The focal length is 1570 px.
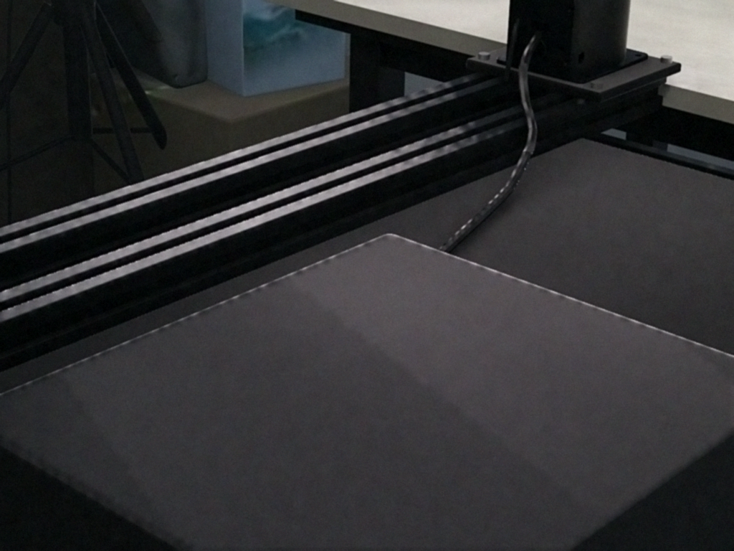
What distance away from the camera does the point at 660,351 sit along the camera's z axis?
669 millimetres

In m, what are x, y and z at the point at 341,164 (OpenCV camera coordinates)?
(-0.017, -0.075, 1.064)

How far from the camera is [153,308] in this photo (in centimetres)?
86.5

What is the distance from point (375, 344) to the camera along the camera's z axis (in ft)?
2.197

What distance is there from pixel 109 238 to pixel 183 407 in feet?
1.093

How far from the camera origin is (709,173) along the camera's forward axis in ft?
3.580

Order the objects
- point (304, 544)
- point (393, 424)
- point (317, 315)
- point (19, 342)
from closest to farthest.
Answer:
point (304, 544) < point (393, 424) < point (317, 315) < point (19, 342)

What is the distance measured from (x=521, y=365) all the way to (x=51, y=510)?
0.664ft

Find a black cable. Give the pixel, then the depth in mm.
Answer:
[525,95], 1105 mm

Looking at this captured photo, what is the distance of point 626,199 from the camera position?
40.38 inches

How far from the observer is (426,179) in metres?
1.028

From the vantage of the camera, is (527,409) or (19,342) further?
(19,342)

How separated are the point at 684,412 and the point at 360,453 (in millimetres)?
133

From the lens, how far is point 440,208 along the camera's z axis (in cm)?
100.5

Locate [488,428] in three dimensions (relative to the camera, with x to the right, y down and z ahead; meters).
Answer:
(0.047, 0.059, 0.605)

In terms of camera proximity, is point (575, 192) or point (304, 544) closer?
point (304, 544)

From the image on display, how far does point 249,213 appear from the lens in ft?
3.052

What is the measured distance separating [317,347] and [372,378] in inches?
1.40
